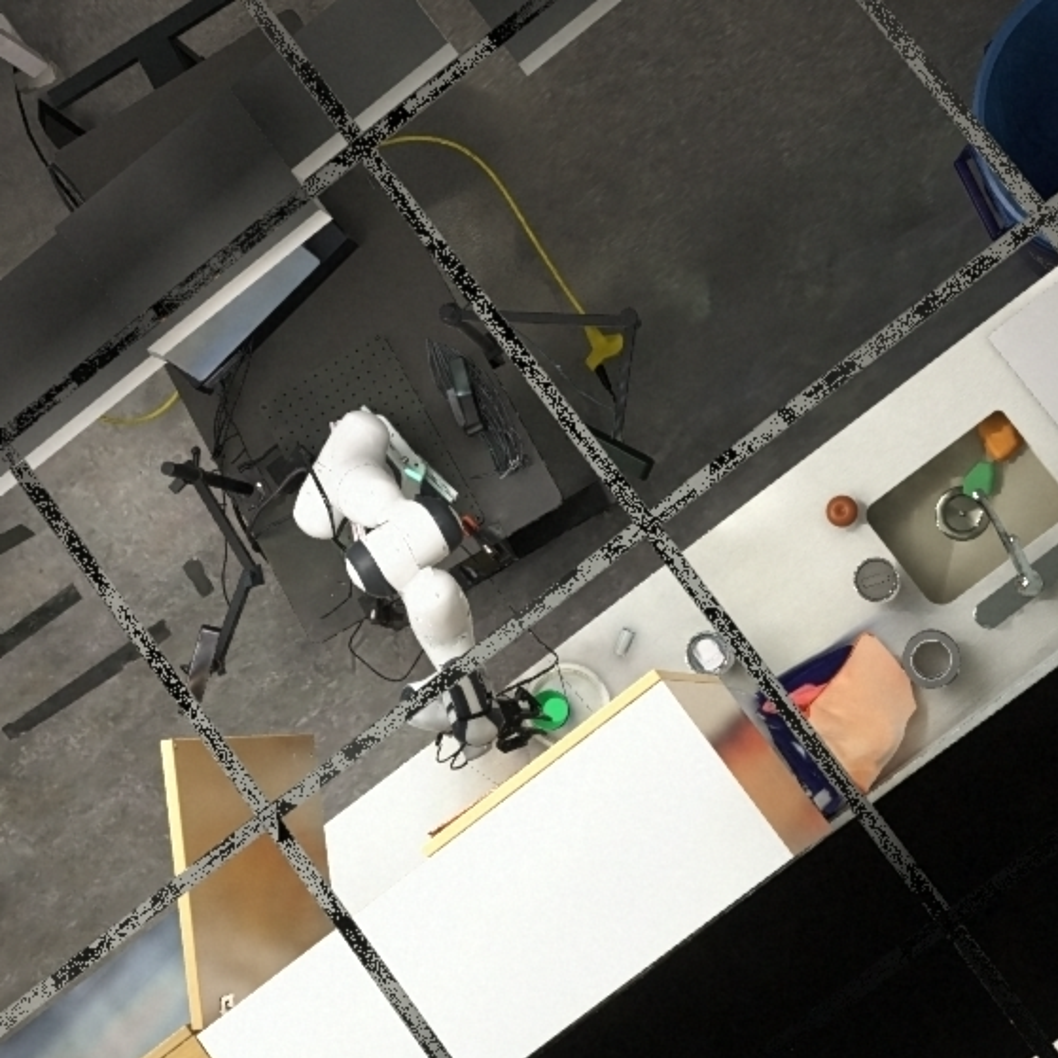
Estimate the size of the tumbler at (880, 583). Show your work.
True span ≈ 9.0 cm
Edges: (860, 564), (893, 596)
Span in pixels = √((893 - 860)² + (596 - 564)²) = 46 px
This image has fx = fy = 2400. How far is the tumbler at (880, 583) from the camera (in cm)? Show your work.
Distance from the camera = focal length · true span / span in pixels = 2400 · 9.0 / 46 = 469.6 cm
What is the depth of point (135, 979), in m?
4.312
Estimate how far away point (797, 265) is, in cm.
572.6
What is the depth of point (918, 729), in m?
4.773
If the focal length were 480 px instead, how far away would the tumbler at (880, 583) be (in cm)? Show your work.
Distance from the camera = focal length · true span / span in pixels = 480 · 9.0 / 46 = 93.9 cm
